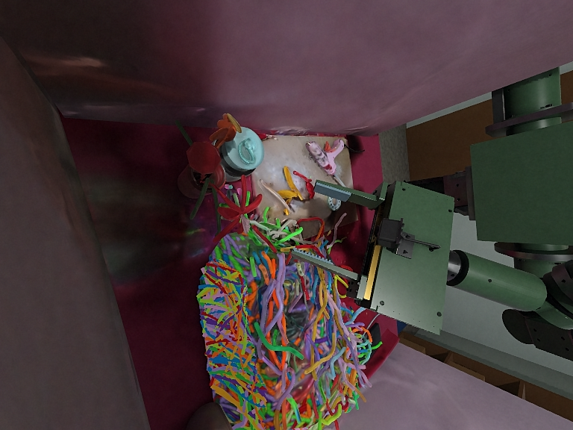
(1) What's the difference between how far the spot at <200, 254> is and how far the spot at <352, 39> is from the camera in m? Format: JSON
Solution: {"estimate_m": 0.140}
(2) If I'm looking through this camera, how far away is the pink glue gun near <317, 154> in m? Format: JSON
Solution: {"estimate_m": 0.510}
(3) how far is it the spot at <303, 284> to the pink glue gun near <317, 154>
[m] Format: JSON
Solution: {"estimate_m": 0.319}
